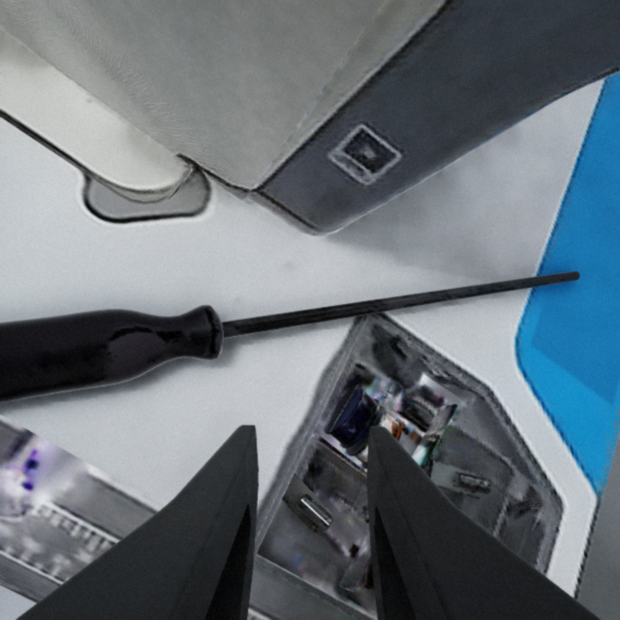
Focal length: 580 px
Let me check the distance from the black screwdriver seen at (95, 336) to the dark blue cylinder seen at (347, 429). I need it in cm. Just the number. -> 9.0
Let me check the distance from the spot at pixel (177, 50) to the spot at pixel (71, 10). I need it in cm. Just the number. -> 3.8
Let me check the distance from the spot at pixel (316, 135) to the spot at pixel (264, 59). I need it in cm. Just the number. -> 2.7
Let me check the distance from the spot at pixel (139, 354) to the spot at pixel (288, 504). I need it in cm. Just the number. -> 7.8
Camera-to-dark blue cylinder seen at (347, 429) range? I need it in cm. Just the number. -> 20.2
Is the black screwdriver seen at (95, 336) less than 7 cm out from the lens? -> no
